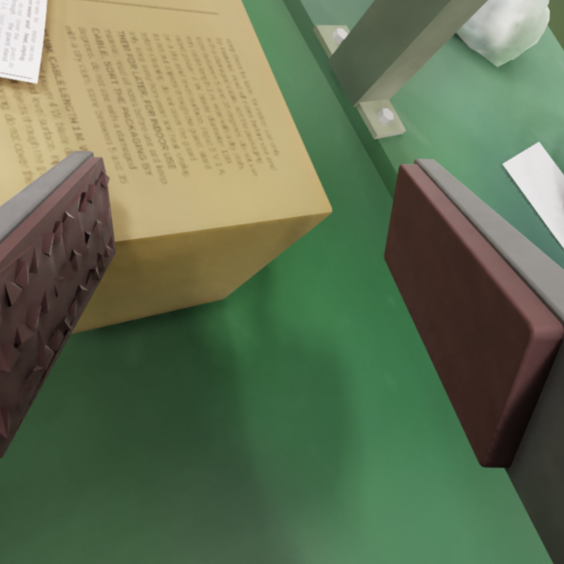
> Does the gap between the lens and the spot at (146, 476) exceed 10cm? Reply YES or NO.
YES
